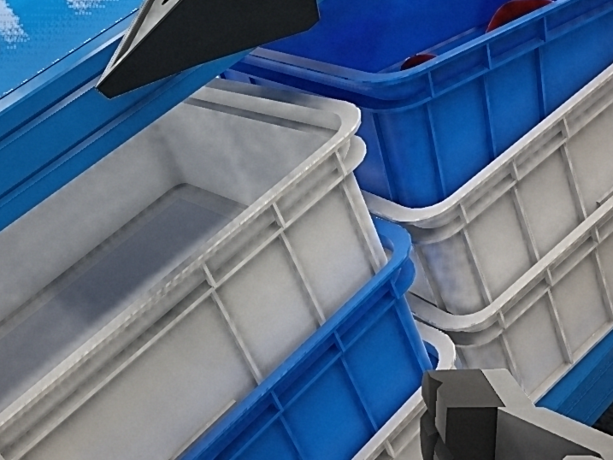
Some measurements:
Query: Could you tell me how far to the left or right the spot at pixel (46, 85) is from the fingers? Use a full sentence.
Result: Relative to the jaws, the side-to-side position of the spot at pixel (46, 85) is 9.5 centimeters to the left.
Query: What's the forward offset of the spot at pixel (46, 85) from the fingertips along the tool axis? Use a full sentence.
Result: To be level with the spot at pixel (46, 85), the gripper must still advance 34.3 centimeters.
